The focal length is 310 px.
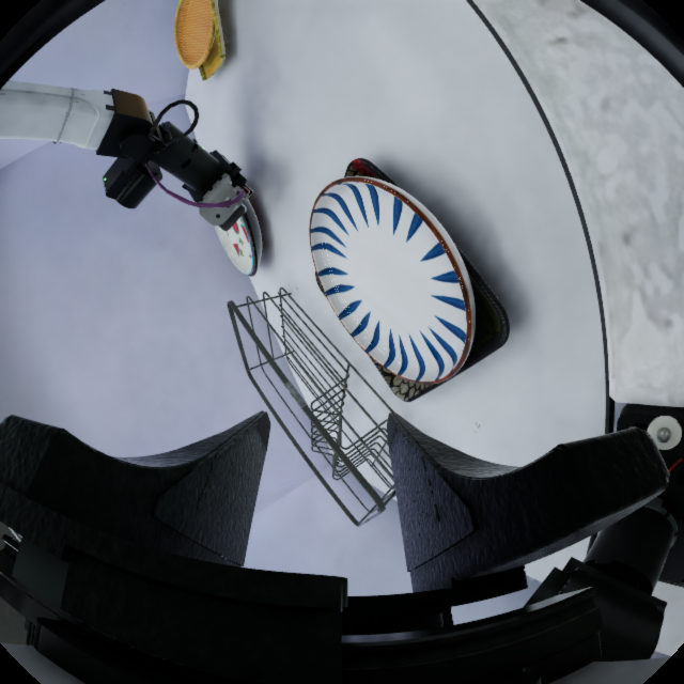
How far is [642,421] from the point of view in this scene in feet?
0.40

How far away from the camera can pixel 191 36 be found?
1.083ft

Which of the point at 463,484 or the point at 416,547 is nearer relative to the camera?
the point at 463,484

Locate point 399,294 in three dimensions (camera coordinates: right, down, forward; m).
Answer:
(0.050, -0.042, 0.270)

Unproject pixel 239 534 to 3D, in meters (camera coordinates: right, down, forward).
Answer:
(-0.037, 0.071, 0.096)

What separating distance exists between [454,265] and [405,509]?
0.14 m

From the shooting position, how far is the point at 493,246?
0.655ft

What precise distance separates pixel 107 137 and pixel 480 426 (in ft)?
1.66

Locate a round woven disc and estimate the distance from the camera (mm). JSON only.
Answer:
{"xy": [195, 47], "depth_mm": 344}

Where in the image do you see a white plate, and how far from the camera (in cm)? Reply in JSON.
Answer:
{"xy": [424, 302], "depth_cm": 24.8}

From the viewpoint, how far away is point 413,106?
0.614ft

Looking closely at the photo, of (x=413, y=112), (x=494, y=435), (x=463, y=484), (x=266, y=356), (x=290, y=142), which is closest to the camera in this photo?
(x=463, y=484)

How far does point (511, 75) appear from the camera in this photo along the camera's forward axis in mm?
119

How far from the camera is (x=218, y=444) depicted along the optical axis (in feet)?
0.29

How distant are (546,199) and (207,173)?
41.0 cm

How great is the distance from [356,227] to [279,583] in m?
0.28

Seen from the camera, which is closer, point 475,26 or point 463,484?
point 463,484

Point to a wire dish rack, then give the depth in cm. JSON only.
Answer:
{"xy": [232, 306], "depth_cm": 47.9}

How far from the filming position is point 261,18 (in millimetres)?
239

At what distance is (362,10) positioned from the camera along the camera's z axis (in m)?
0.15
